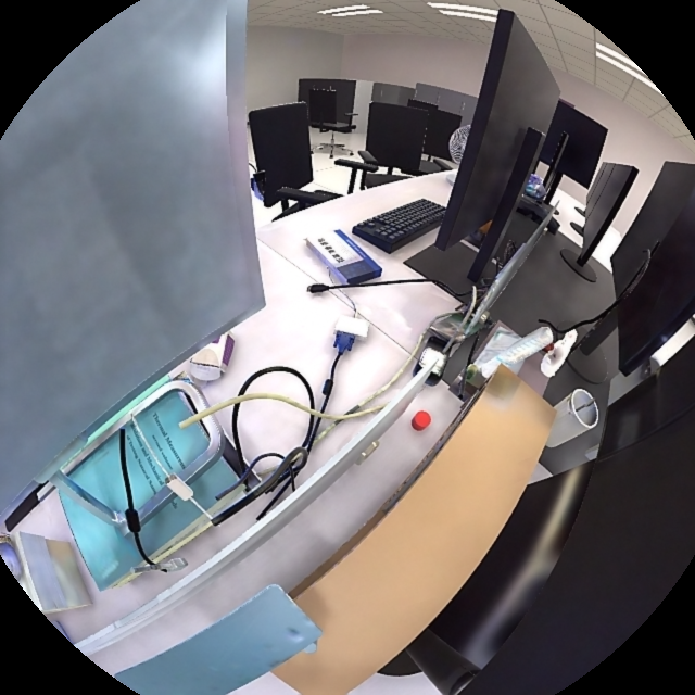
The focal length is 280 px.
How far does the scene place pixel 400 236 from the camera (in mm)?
653

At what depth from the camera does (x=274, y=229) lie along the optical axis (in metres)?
0.698

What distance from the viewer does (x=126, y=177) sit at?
95 millimetres

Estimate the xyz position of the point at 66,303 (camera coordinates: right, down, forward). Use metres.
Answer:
(-0.162, -0.025, 0.101)

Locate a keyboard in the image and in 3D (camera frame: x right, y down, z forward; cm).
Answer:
(386, 237), at (9.6, -27.4, 65.3)

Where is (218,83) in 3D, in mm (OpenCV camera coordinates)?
(-79, -162, 102)

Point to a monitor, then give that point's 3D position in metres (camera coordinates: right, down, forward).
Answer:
(533, 96), at (0.345, -0.465, 0.279)

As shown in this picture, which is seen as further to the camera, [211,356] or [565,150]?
[565,150]

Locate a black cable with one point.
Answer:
(317, 288)

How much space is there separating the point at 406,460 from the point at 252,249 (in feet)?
1.121

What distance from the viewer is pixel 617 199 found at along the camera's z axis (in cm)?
42.8

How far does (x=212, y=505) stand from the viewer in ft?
0.779

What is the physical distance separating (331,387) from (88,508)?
0.374m

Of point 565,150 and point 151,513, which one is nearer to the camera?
point 151,513

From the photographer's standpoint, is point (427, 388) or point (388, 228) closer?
point (427, 388)

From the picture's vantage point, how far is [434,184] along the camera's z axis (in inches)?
41.14

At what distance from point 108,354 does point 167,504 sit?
7.43 inches

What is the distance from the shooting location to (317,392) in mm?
434

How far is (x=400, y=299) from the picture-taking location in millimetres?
573

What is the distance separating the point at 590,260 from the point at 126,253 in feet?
4.942
